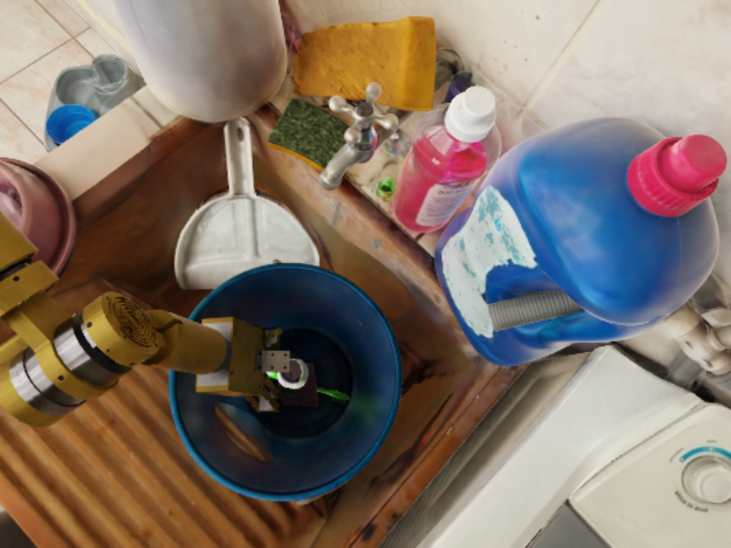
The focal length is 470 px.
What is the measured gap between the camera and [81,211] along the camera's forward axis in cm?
59.3

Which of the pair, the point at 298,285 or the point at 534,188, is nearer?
the point at 534,188

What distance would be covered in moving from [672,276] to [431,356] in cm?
51.7

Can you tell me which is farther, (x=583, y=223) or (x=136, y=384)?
(x=136, y=384)

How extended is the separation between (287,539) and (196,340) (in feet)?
1.104

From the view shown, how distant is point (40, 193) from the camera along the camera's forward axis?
54.8cm

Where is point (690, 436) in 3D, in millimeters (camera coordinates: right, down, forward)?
(357, 178, 508)

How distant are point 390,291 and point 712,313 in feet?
1.382

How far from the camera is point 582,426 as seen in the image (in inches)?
21.72

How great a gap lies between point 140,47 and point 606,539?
30.45 inches

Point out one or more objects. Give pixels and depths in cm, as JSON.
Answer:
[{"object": "grey drain hose", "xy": [538, 306], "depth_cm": 42.3}, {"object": "large blue detergent jug", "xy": [523, 226], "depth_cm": 37.4}, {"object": "large worn yellow sponge", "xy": [354, 60], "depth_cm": 50.8}]

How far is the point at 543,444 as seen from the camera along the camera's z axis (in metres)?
0.549

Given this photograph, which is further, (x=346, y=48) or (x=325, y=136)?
(x=325, y=136)

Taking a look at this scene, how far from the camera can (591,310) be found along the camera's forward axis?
35.3 cm

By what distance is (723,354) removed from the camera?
435 mm

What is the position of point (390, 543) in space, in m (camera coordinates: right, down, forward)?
(0.034, 0.371, 0.643)

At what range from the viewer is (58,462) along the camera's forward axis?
54.1cm

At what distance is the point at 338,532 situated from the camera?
0.586 metres
